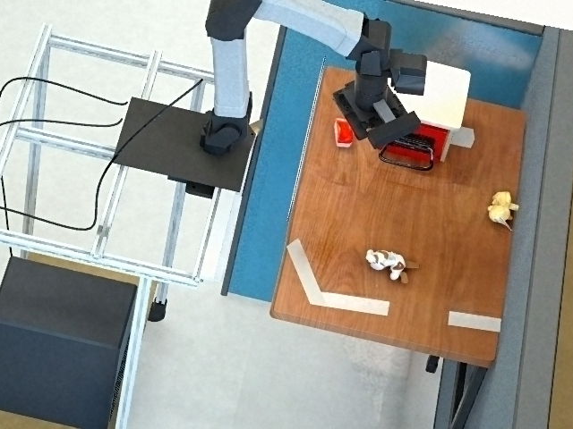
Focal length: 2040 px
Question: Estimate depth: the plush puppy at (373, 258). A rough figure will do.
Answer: 357 cm

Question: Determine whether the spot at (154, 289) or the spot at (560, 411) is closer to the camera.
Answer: the spot at (560, 411)

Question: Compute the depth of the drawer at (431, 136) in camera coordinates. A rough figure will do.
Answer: 371 cm

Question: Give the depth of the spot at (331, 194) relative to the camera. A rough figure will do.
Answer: 368 cm

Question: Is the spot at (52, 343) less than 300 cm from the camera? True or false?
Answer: false

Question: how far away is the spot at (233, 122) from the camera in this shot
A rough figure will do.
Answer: 358 cm

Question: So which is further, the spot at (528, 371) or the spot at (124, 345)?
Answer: the spot at (124, 345)

